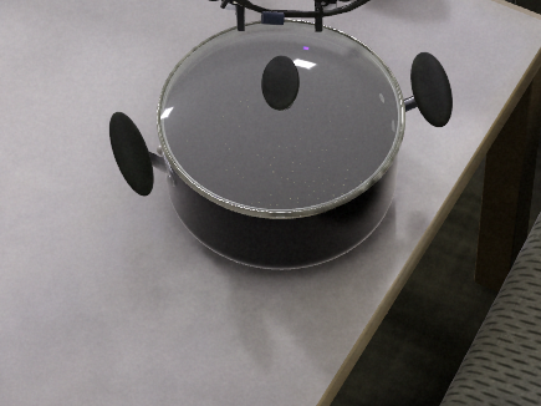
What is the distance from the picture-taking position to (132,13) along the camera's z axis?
2606 millimetres

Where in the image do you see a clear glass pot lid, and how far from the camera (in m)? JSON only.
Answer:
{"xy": [259, 131], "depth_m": 2.343}

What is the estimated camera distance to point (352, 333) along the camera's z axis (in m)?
2.37

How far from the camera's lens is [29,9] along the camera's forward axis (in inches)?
102.78

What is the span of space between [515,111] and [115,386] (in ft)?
1.90

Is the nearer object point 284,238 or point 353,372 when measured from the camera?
point 284,238

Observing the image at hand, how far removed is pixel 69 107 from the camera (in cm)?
253.3

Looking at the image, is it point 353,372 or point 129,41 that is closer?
point 129,41

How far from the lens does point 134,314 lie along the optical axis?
238.4 cm

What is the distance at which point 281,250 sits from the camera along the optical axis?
236.7 cm

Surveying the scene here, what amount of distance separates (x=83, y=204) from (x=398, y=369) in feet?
1.82

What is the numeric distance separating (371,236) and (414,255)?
1.83 inches

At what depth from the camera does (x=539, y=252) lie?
2447mm

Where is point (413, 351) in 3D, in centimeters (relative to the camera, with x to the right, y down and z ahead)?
(16.3, 16.9, 288.2)

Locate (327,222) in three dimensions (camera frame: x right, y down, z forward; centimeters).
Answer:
(5.3, 1.8, 234.6)

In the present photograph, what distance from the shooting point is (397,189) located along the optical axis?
2468 mm

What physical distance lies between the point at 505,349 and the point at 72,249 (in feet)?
1.39

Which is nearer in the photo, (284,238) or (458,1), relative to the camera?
(284,238)
